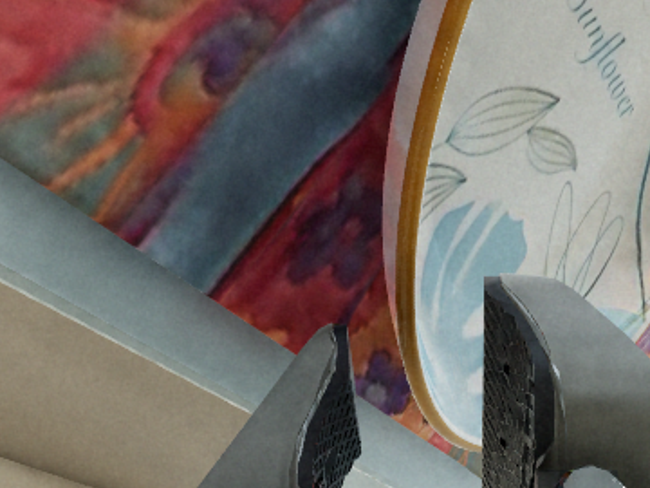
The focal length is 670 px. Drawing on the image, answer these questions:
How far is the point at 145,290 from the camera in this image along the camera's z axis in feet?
0.423

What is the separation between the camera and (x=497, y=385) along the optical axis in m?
0.103

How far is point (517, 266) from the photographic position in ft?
0.667

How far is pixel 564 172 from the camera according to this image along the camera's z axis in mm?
200

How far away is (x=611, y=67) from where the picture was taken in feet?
0.636

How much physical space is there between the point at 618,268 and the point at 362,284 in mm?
133

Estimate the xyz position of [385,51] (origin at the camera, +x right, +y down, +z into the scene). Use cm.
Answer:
(1.3, -3.9, 13.6)

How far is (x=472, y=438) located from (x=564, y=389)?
0.311 ft

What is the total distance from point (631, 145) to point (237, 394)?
0.530ft

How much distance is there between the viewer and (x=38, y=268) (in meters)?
0.113

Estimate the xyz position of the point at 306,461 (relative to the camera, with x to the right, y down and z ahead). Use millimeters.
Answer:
(-2, 32, 99)

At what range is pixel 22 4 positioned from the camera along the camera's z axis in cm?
9.4

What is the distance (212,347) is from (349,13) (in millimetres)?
74

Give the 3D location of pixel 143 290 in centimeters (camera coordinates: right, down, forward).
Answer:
(-3.3, 0.9, 12.9)

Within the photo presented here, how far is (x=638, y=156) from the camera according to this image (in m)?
0.236

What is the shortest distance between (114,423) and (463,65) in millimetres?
477

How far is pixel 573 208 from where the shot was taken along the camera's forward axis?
21.5cm
